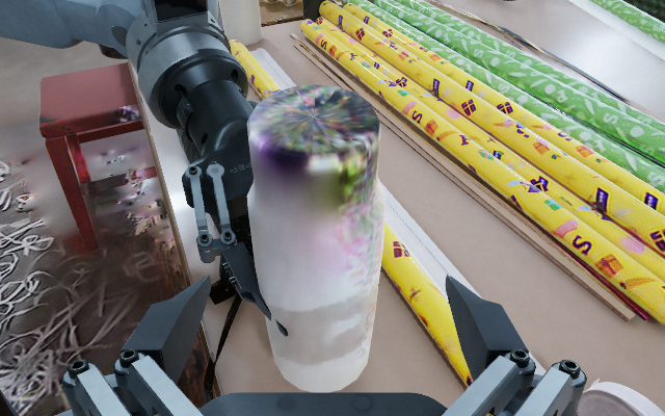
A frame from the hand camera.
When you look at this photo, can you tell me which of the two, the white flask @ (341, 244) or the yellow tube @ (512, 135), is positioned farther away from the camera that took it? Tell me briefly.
The yellow tube, by depth.
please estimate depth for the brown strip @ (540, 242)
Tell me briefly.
45.5 cm.
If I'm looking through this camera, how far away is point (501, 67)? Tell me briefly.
64.4 cm from the camera.
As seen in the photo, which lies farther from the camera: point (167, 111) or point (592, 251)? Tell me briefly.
Point (592, 251).
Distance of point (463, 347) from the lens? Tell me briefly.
Close to 16.8 cm.
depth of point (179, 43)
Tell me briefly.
That's 31.6 cm.
